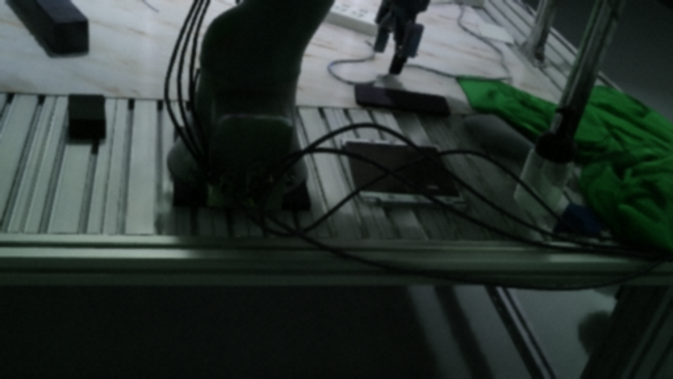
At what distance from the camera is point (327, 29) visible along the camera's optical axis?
158.0 cm

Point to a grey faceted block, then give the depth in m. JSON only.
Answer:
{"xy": [510, 142], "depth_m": 1.237}

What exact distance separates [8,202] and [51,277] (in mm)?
141

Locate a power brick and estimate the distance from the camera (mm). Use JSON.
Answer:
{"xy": [83, 112], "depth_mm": 1062}

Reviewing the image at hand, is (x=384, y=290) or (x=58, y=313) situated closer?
(x=58, y=313)

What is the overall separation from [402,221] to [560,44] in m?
0.951

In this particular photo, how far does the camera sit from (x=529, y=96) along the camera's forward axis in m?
1.432

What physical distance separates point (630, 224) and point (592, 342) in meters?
1.078

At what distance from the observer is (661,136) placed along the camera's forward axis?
4.309 ft

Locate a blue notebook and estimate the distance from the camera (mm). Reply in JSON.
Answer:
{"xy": [581, 223], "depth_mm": 1091}

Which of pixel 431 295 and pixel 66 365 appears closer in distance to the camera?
pixel 66 365

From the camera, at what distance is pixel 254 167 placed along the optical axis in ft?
3.048

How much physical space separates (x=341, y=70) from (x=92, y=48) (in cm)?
45.6

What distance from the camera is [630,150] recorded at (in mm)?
1233

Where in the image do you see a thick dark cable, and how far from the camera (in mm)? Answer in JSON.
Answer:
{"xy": [468, 217], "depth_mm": 1006}

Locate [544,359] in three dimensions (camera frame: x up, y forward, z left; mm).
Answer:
(-389, 1678, -476)

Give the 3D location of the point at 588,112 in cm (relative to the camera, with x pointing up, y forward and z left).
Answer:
(13.7, 131.3, -45.0)

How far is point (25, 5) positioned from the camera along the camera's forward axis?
53.34 inches

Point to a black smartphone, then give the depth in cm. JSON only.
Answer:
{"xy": [418, 99], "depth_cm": 133.7}

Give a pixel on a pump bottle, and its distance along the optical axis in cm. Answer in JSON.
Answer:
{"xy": [548, 154], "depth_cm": 105.1}

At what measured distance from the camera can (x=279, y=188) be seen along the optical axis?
0.967 m

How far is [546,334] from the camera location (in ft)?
6.611

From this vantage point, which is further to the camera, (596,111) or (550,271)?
(596,111)
